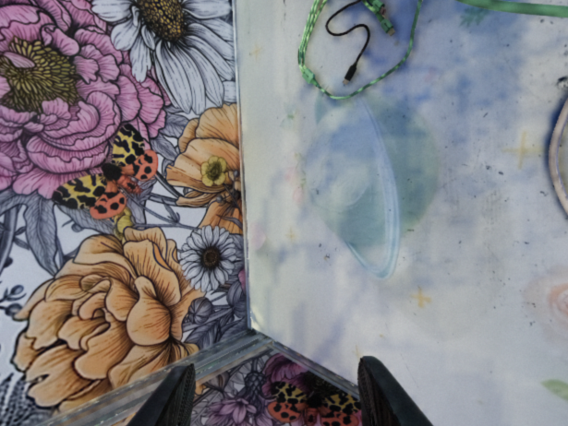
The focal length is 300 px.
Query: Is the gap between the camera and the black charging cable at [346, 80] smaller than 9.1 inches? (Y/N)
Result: N
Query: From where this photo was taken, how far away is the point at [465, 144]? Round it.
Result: Roughly 12 inches.
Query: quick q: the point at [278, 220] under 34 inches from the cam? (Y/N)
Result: Y
